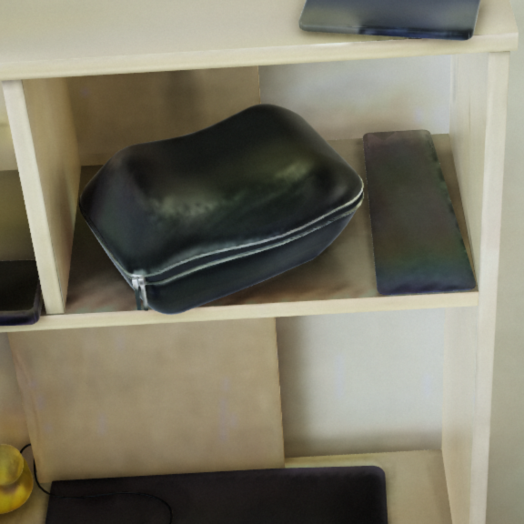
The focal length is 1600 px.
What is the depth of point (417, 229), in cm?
153.4
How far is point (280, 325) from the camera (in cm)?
187.0
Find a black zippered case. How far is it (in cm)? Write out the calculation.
Location: (225, 207)
Endpoints: (104, 250), (340, 155)
Size in pixels = √((340 − 104)² + (250 − 155)²) = 254 px
True size ≈ 23.1 cm
Depth = focal length × true size ÷ size in pixels = 1600 × 23.1 ÷ 254 = 145.5 cm
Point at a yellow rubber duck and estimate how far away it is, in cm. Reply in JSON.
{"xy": [3, 476], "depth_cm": 187.6}
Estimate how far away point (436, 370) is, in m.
1.930
